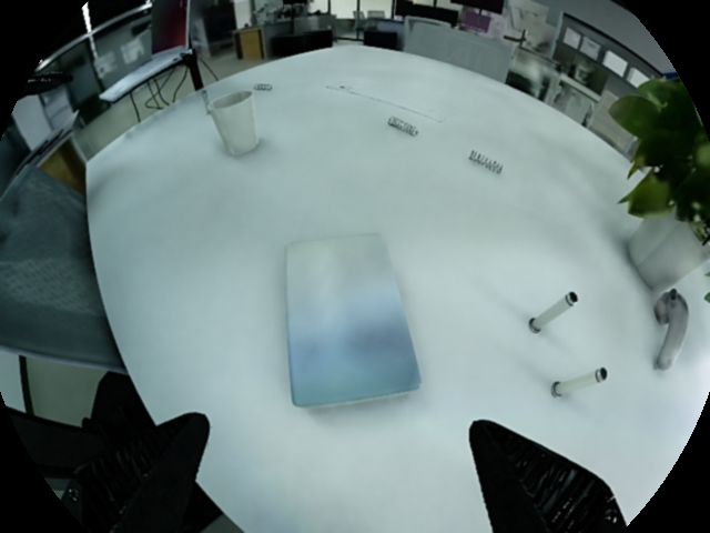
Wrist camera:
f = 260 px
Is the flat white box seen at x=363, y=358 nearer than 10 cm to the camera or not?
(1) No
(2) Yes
1
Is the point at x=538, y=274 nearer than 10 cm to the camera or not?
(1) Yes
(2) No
2
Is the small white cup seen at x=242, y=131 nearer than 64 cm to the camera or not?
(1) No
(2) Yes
2
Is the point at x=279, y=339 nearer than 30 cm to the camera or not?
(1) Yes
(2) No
1
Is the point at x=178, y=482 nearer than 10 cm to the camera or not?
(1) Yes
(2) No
1
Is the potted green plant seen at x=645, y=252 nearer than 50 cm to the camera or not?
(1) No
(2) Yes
2
